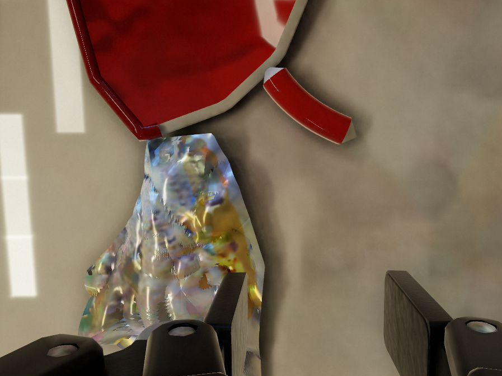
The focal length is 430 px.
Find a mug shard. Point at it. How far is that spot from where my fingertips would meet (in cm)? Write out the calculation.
Where the fingertips would meet: at (315, 305), depth ≈ 12.2 cm
Mug shard: at (320, 120), depth ≈ 13.1 cm
Forward = object depth - fingertip depth = 13.1 - 12.2 = 0.9 cm
Right of the fingertips ≈ 0.2 cm
Down from the fingertips ≈ -5.5 cm
Total distance = √(forward² + right² + down²) = √(0.9² + 0.2² + (-5.5)²) = 5.6 cm
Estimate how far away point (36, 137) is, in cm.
14.6
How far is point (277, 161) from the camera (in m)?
0.147
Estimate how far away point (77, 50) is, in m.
0.142
